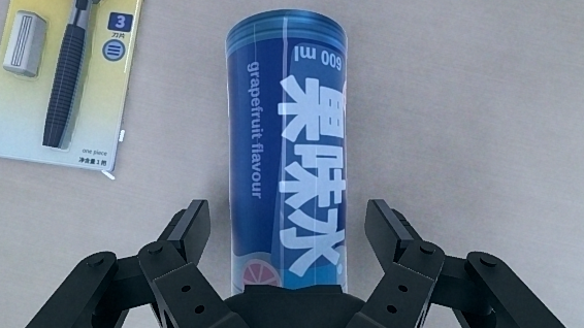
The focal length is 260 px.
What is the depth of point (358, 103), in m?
0.183
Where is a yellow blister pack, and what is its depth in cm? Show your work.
Location: (75, 63)
Opposite edges: (5, 26), (135, 50)
Span in the image = sqrt((135 - 5)^2 + (50 - 26)^2) = 132 px
Actual span: about 9.3 cm
Distance from the camera = focal length * actual span / span in the image = 260 * 9.3 / 132 = 18.3 cm
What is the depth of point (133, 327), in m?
0.173
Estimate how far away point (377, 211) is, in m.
0.128
